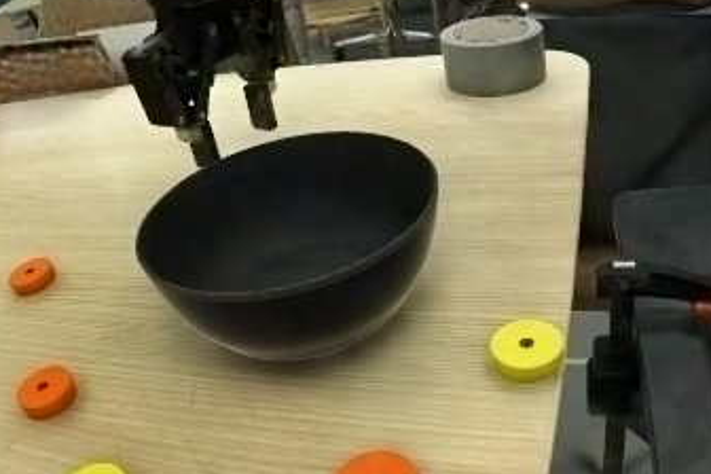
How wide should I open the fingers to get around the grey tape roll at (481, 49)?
9.3 cm

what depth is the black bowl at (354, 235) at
46.7 cm

